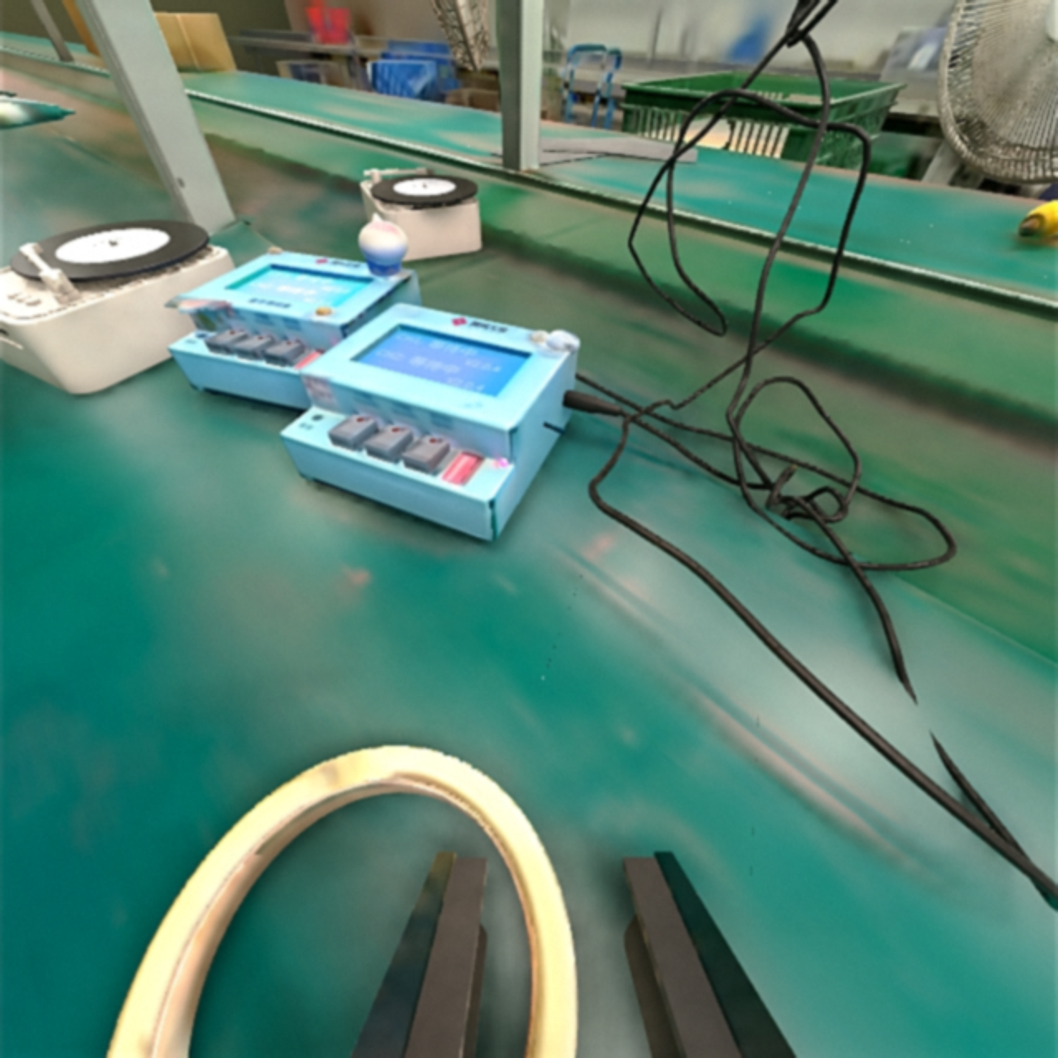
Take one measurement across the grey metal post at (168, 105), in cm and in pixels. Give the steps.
Real size ~ 5.1 cm
Edge pixels: (134, 122), (188, 96)
Size in pixels = sqrt((188 - 134)**2 + (122 - 96)**2) = 60 px
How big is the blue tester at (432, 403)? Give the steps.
Real size ~ 11.1 cm
Edge pixels: (310, 363), (553, 444)
Size in pixels = sqrt((553 - 310)**2 + (444 - 363)**2) = 256 px
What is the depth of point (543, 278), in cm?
41.7
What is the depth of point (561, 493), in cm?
20.8
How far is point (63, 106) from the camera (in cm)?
108.2
